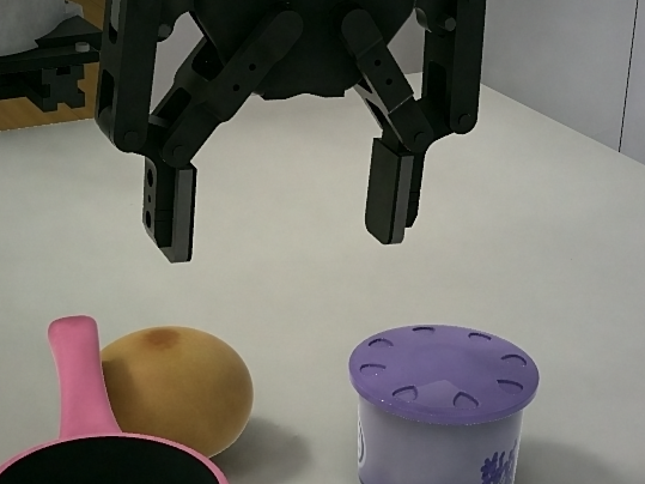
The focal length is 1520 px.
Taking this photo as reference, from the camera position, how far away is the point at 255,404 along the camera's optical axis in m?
0.685

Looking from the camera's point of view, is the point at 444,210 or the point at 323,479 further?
the point at 444,210

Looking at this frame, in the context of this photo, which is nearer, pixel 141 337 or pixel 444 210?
pixel 141 337

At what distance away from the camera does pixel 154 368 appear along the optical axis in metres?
0.608

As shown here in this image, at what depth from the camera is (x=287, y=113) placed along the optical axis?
3.453 ft

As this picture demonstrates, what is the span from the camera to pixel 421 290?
80.0cm

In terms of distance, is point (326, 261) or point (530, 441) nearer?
point (530, 441)

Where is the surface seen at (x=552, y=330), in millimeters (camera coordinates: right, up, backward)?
(115, -44, -763)

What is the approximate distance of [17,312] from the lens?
0.760m

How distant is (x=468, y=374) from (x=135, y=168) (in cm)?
39.9

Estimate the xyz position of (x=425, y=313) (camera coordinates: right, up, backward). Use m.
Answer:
(0.052, -0.036, -0.775)

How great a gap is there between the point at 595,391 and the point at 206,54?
0.270 m

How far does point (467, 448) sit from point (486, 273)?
9.56 inches

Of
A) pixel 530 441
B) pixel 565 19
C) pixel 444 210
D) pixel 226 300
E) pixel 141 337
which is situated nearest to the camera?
pixel 141 337

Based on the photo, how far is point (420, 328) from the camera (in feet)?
2.108

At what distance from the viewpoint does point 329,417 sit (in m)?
0.676

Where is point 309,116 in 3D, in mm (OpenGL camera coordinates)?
(-9, 86, -1047)

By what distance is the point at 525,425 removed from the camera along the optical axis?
2.218ft

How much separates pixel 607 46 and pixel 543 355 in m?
0.326

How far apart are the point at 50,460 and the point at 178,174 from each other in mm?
112

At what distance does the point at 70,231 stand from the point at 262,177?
0.140 meters

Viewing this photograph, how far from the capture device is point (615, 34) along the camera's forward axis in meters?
0.986

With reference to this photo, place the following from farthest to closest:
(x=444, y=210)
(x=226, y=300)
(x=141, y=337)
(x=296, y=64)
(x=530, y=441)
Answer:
(x=444, y=210) → (x=226, y=300) → (x=530, y=441) → (x=141, y=337) → (x=296, y=64)
